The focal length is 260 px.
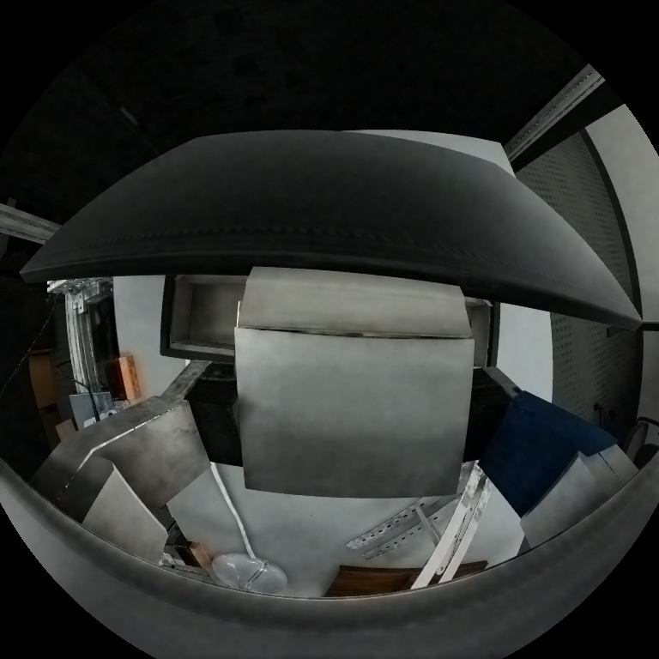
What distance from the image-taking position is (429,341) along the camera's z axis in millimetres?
43

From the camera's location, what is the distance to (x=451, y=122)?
32.5cm

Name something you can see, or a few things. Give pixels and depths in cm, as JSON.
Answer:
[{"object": "lamp cable", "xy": [238, 520], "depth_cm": 27.1}, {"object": "table lamp", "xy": [235, 568], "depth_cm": 25.8}, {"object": "small orange block", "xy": [129, 366], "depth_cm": 25.8}, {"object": "laptop stand", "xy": [439, 559], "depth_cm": 18.0}, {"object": "grey box", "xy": [363, 327], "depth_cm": 4.1}]

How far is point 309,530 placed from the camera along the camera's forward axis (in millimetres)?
278

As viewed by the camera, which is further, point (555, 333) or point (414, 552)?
point (555, 333)

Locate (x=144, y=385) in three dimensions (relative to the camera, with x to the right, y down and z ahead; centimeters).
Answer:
(-24.4, 7.4, 27.2)

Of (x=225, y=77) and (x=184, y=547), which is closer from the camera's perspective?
(x=225, y=77)

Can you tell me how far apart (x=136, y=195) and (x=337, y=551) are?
0.442 meters

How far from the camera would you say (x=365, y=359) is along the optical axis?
43mm

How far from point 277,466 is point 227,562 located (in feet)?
1.418

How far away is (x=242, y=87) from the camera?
0.223m

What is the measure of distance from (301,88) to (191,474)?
1.397ft

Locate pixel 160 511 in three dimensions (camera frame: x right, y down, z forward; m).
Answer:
(-1.136, 1.228, 1.151)

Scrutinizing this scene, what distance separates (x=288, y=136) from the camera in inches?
5.04

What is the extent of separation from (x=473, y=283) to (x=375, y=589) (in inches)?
19.77

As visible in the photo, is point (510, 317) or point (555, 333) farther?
point (555, 333)

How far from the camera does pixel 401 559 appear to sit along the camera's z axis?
280mm

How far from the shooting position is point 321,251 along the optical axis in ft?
0.144
